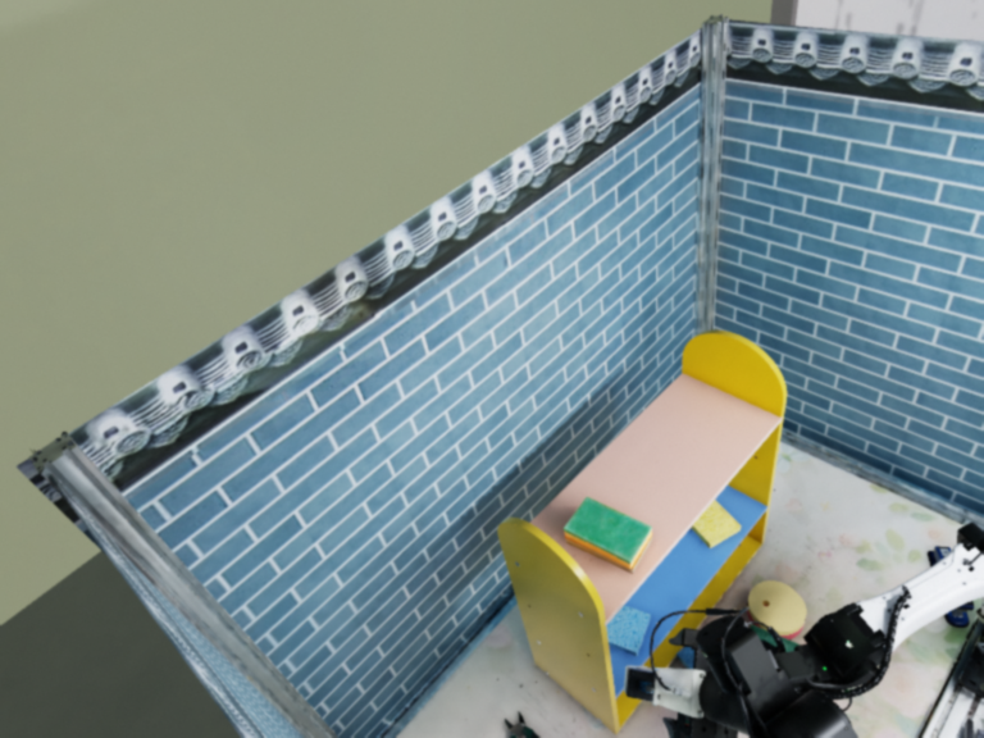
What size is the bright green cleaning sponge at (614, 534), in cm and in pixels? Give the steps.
Physical size ≈ 11.6 cm
Edge pixels: (574, 513), (643, 549)
Size in pixels = √((643 - 574)² + (549 - 513)²) = 78 px
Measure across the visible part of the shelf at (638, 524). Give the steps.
Physical size ≈ 69.3 cm
Edge pixels: (534, 660), (768, 356)
Size in pixels = √((768 - 534)² + (660 - 356)²) = 384 px
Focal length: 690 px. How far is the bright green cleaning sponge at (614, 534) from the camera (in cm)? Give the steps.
Distance from the camera = focal length · physical size / size in pixels = 690 · 11.6 / 78 = 102.6 cm
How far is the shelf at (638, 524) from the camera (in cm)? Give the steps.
Distance from the camera = focal length · physical size / size in pixels = 690 · 69.3 / 384 = 124.5 cm
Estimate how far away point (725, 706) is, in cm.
76.0
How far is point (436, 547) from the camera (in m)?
1.237
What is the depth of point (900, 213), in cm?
119.2
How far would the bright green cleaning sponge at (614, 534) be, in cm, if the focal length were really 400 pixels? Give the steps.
Distance from the camera = focal length · physical size / size in pixels = 400 · 11.6 / 78 = 59.5 cm
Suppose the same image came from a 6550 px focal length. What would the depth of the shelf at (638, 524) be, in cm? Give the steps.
Distance from the camera = focal length · physical size / size in pixels = 6550 · 69.3 / 384 = 1182.1 cm
